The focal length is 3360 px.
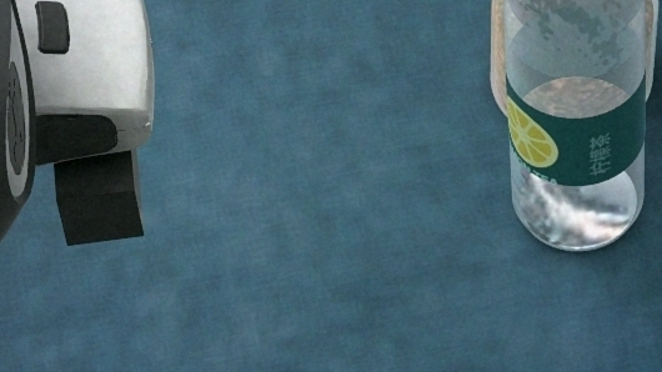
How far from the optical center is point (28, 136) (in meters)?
0.979

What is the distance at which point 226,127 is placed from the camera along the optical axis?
1655mm

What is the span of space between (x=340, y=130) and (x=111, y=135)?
0.594 meters

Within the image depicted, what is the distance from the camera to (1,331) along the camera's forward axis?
1.595 metres

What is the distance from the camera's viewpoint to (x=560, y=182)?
5.071 feet

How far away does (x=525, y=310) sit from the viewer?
5.182 feet

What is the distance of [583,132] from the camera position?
59.56 inches

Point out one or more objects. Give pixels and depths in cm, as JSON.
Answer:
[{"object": "clear water bottle", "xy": [595, 196], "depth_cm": 155.4}]

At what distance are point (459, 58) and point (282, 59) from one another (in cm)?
8.8

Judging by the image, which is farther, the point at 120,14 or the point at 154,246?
the point at 154,246

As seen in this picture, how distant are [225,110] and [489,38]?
0.449 ft

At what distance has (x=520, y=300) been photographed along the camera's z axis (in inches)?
62.32

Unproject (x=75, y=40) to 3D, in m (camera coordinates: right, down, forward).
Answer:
(-0.081, -0.046, 1.064)

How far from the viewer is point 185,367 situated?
157.5cm

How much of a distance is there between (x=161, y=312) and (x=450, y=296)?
0.137m

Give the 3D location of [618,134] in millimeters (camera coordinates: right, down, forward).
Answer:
(131, -24, 1523)
